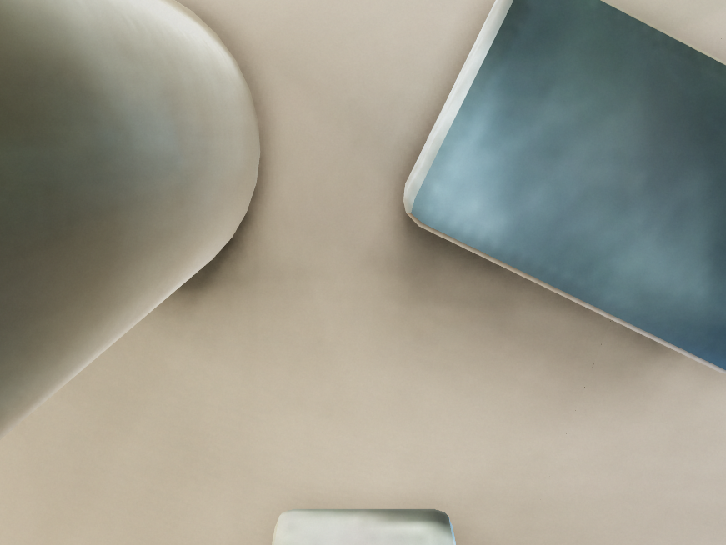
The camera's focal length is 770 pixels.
From where the picture was taken, the dark blue-grey block near <628, 172> is about 151 millimeters away.
Along the camera's viewing axis, pixel <578, 67> is 147 millimeters out.
Between the dark blue-grey block near <628, 172> and pixel <172, 236>, the distance is 90 millimeters.
The range from the camera to pixel <329, 390> is 196 millimeters.
Measured from the camera, pixel <651, 300> is 156 millimeters away.
